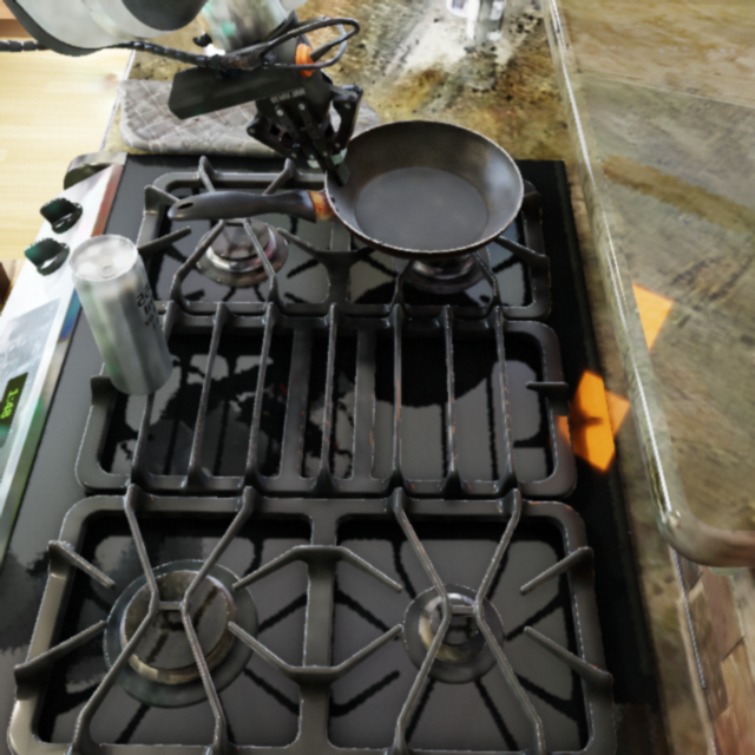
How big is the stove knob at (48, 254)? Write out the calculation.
Real size ≈ 3.8 cm
Edge pixels: (37, 240), (60, 267)
Apparent size = sqrt((60 - 37)^2 + (267 - 240)^2) = 35 px
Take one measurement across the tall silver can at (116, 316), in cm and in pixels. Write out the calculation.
Real size ≈ 5.7 cm
Edge pixels: (89, 326), (154, 304)
Apparent size = sqrt((154 - 89)^2 + (326 - 304)^2) = 69 px
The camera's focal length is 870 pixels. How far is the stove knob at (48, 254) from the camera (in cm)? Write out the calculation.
Distance = focal length * real size / apparent size = 870 * 3.8 / 35 = 94.5 cm
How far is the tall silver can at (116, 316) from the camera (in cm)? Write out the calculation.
Distance = focal length * real size / apparent size = 870 * 5.7 / 69 = 71.9 cm
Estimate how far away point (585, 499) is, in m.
0.80
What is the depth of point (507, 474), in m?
0.76
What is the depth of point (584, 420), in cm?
85.8
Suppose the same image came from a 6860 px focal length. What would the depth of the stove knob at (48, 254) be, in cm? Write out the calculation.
Distance = focal length * real size / apparent size = 6860 * 3.8 / 35 = 744.8 cm
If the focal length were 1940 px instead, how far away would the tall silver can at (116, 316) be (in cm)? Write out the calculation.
Distance = focal length * real size / apparent size = 1940 * 5.7 / 69 = 160.3 cm
